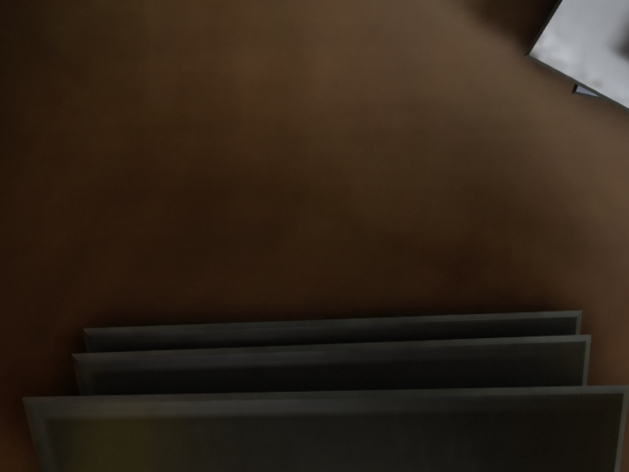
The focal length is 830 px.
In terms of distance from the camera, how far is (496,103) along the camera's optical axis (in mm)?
88

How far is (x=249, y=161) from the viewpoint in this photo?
0.091 metres

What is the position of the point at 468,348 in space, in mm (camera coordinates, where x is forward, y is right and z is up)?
(92, 17, -12)

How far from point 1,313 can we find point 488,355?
0.189 ft

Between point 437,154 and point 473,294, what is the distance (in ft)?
0.059

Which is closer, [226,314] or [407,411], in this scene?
[407,411]

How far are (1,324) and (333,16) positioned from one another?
0.054 m

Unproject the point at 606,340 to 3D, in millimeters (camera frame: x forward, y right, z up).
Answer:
(100, 35, -12)

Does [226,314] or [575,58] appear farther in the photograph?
[226,314]

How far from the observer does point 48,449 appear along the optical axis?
82mm

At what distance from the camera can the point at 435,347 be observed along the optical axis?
92 mm

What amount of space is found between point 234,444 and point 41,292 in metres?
0.033

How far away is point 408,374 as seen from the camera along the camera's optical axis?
0.305 ft

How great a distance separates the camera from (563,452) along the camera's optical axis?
8.0cm

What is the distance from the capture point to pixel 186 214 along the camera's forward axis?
94mm

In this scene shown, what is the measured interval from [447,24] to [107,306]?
0.051m

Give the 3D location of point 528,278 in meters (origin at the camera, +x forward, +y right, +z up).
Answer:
(0.096, 0.025, -0.005)

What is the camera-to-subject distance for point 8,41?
0.086 m

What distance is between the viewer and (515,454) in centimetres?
8.0

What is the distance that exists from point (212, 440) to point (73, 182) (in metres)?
0.033
